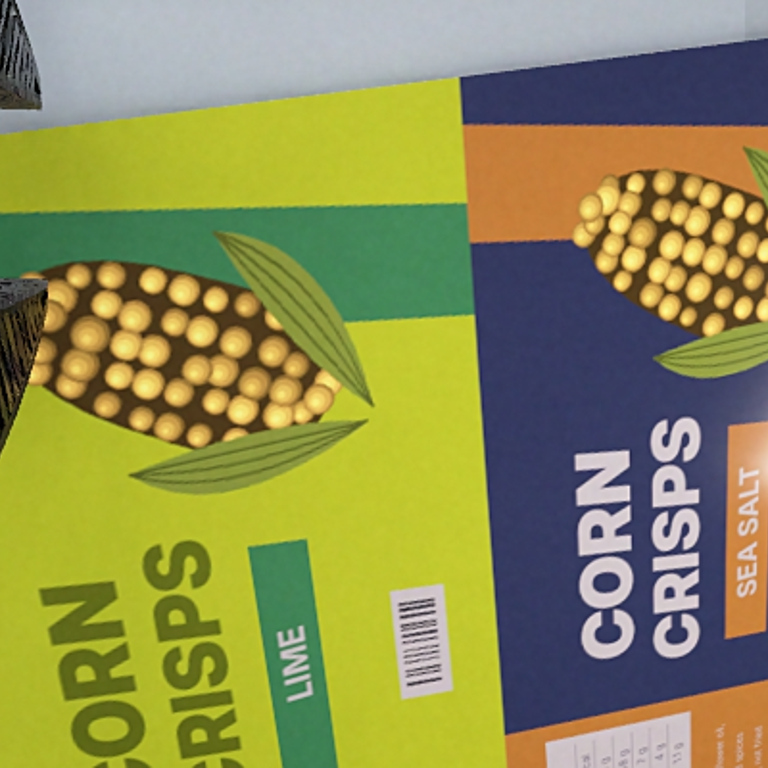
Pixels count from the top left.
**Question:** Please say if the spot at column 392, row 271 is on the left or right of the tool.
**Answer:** Should be right.

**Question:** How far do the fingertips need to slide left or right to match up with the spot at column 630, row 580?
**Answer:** 13.2 cm to the right, approximately.

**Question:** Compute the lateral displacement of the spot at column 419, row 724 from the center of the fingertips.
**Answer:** 6.8 cm to the right, roughly.

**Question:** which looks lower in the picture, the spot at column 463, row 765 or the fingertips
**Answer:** In the picture, the spot at column 463, row 765 appears lower than the fingertips.

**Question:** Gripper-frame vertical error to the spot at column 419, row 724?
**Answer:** It's 15.5 cm down in the gripper's frame.

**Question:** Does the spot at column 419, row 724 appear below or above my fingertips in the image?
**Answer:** In the image, the spot at column 419, row 724 is below the fingertips.

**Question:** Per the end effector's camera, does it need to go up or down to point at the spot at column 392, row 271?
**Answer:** I'd say down.

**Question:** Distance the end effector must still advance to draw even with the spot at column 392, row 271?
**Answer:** 7.6 cm along the approach axis.

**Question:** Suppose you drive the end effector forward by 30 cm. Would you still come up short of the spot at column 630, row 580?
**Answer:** no

